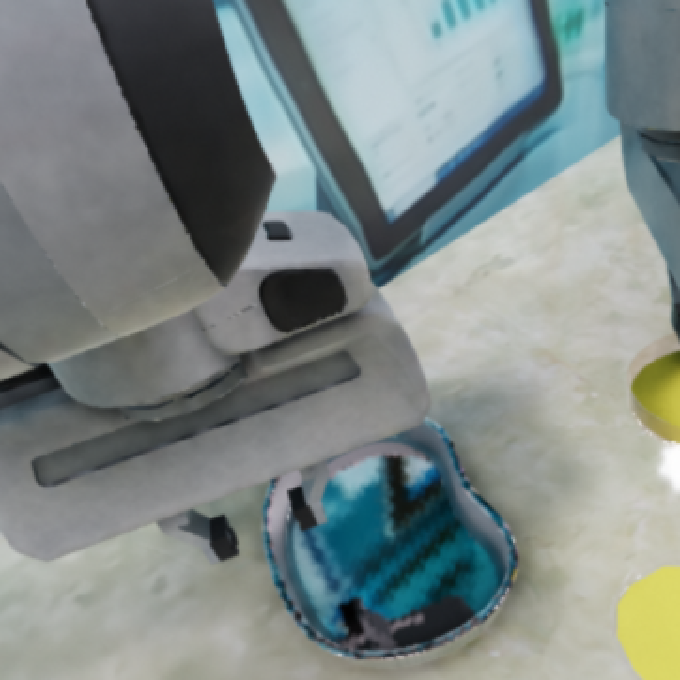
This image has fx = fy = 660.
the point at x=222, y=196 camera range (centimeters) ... 14.8
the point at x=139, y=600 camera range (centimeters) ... 39.3
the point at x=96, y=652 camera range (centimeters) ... 36.7
